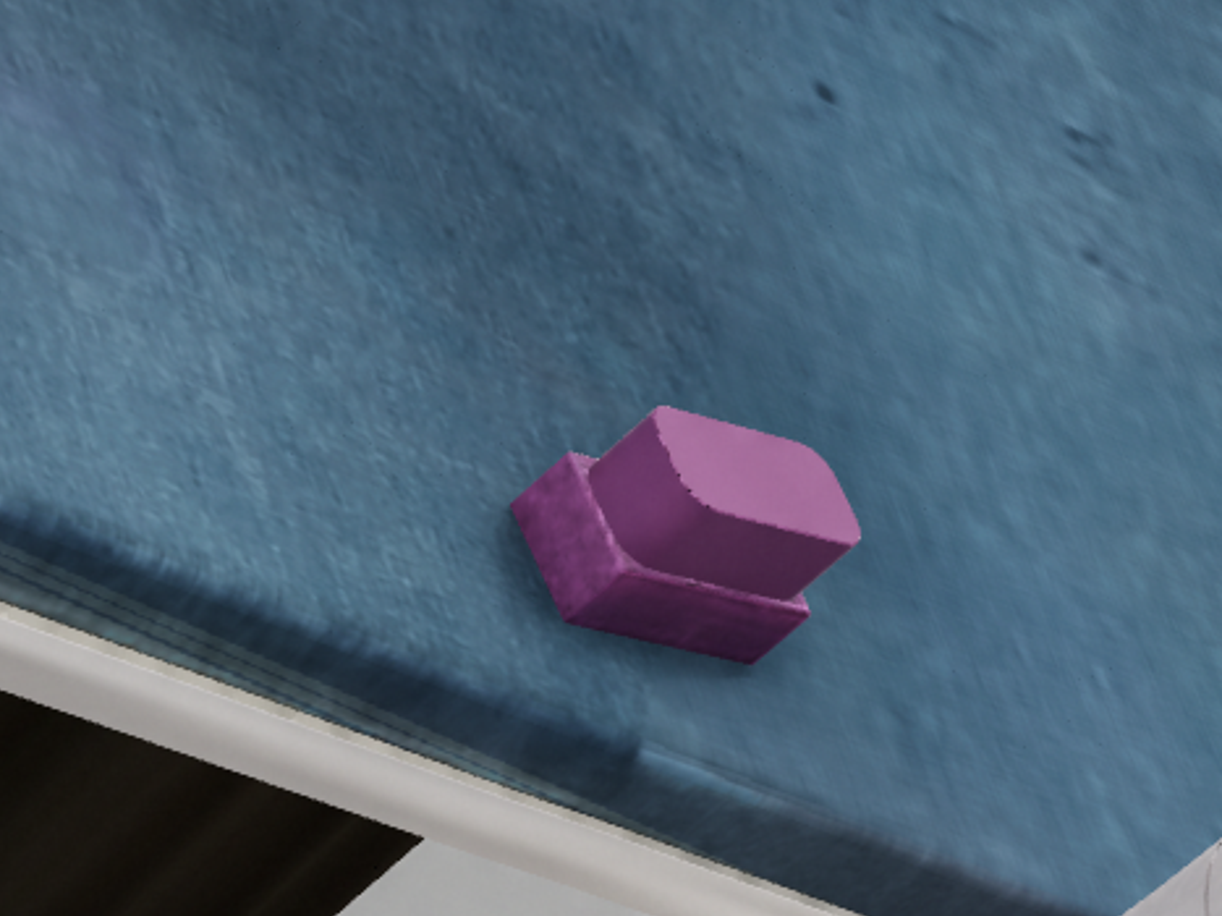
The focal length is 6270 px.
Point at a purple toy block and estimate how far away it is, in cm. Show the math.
Pixel: (713, 509)
Edges: (525, 492), (829, 567)
Size in the image = sqrt((829 - 525)^2 + (567 - 492)^2) = 313 px
Actual size: about 6.6 cm
Depth = focal length * actual size / size in the image = 6270 * 6.6 / 313 = 132.2 cm
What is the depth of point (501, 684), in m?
1.237
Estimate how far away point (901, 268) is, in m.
1.492
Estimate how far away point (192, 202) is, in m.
1.264
